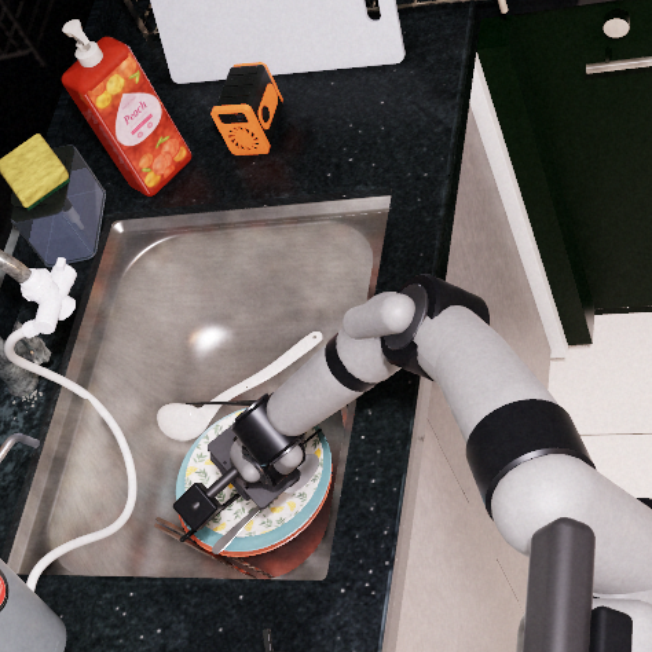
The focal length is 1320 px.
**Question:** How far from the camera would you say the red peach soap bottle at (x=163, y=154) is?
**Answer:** The camera is 1.83 m from the red peach soap bottle at (x=163, y=154).

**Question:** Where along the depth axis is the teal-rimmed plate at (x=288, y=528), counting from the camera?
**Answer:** Close to 1.72 m.

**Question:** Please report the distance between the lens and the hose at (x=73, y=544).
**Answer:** About 1.59 m from the camera.

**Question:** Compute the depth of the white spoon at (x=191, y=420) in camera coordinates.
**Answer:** Somewhere near 1.89 m.

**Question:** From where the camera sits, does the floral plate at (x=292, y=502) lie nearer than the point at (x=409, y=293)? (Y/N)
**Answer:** N

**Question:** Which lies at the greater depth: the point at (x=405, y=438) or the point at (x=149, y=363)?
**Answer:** Farther: the point at (x=149, y=363)

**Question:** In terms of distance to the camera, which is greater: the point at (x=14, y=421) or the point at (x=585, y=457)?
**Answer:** I'd go with the point at (x=14, y=421).

